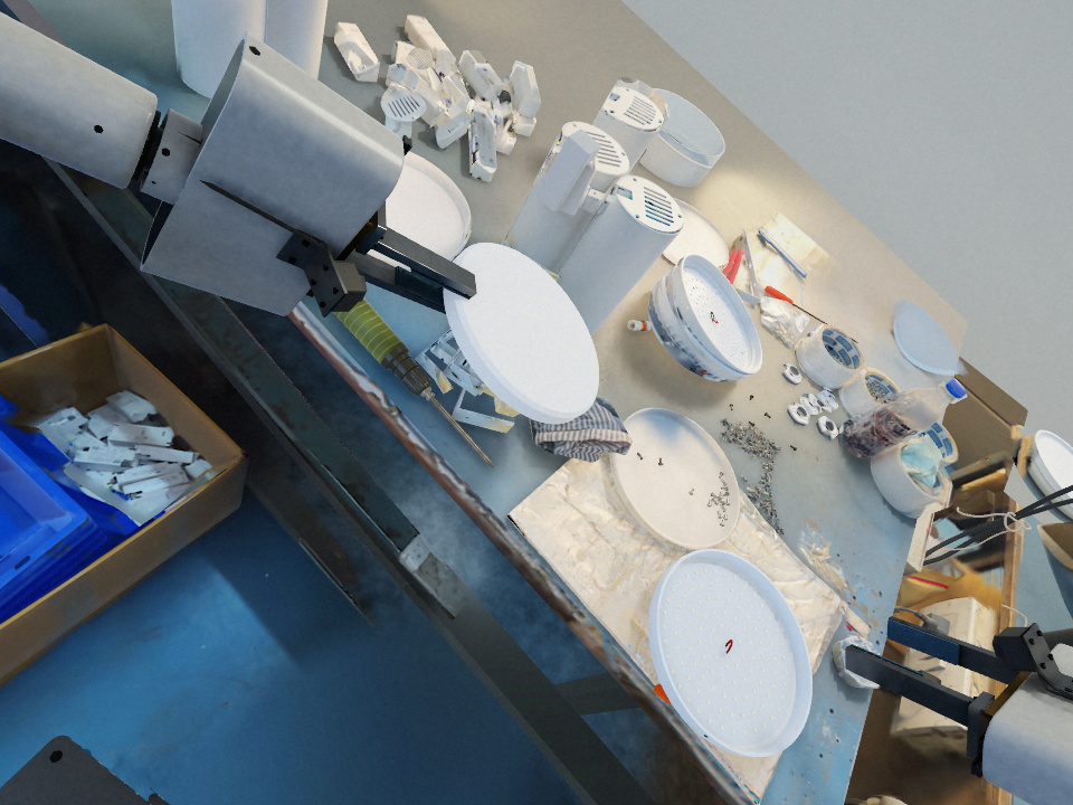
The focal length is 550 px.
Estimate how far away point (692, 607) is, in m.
0.528
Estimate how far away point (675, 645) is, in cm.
50.0
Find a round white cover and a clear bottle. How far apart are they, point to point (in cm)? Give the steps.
Round white cover: at (540, 366), depth ~ 44.9 cm
Clear bottle: at (912, 416), depth ~ 72.6 cm
Difference in the image plane ~ 49.6 cm
Depth difference = 72.6 - 44.9 = 27.7 cm
Total distance = sqrt(difference in the image plane**2 + depth difference**2) = sqrt(49.6**2 + 27.7**2) = 56.8 cm
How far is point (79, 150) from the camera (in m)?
0.262
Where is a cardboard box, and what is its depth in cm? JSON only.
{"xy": [159, 466], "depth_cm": 105.0}
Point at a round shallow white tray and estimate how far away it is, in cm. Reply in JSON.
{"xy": [718, 661], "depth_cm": 51.1}
